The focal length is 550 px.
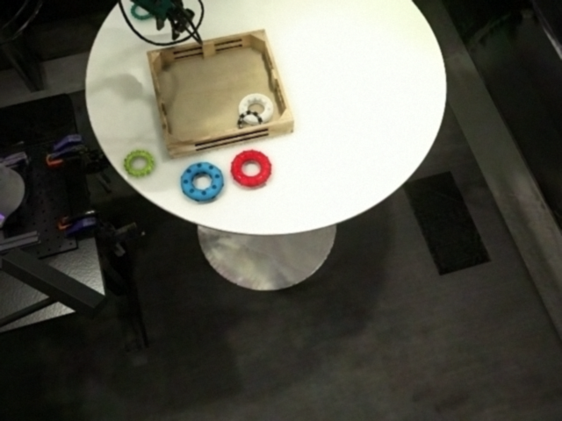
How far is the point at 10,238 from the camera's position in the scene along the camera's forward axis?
127.2cm

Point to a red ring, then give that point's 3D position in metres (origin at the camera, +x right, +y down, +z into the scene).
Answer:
[266,168], at (-0.033, -0.095, 1.248)

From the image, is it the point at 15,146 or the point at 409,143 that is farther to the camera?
the point at 15,146

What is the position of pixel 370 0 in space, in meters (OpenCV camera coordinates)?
(0.244, -0.576, 1.493)

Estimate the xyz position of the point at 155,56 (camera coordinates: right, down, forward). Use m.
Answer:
(-0.307, -0.378, 1.338)

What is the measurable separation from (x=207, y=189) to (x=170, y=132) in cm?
19.2

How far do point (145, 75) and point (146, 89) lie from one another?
0.142ft

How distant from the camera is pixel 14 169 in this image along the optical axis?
1.37m

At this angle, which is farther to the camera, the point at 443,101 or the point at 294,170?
the point at 443,101

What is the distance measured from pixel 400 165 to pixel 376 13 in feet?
1.53

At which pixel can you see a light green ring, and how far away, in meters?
(131, 169), 1.259 meters

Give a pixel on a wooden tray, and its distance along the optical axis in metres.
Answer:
[211,81], 1.373 metres

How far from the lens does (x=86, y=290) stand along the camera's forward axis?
2.870ft

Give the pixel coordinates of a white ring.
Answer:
(259, 99)

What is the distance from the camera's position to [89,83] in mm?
1367

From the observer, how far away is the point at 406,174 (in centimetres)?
127.9

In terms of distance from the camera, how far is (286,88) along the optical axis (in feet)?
4.50

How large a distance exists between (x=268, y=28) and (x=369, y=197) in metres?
0.55

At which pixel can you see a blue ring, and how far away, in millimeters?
(211, 170), 1244 millimeters

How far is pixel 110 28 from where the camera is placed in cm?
143.9

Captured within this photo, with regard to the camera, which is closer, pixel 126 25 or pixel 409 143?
pixel 409 143

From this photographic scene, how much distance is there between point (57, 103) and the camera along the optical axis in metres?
1.46
